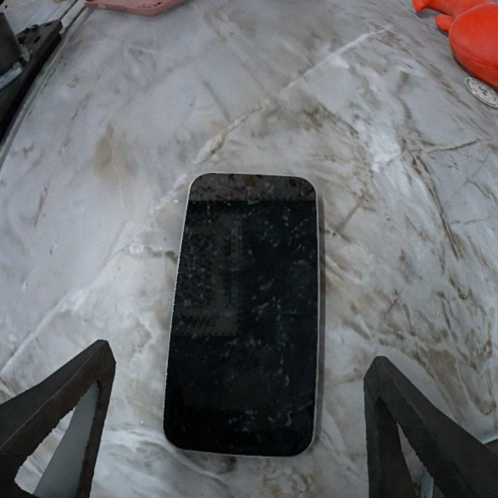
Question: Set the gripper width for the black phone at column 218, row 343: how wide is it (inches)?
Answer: roughly 3 inches

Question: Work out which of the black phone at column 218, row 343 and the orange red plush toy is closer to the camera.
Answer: the black phone

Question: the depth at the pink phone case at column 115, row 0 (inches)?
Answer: roughly 12 inches

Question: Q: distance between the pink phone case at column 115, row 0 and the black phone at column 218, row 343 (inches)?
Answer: roughly 17 inches

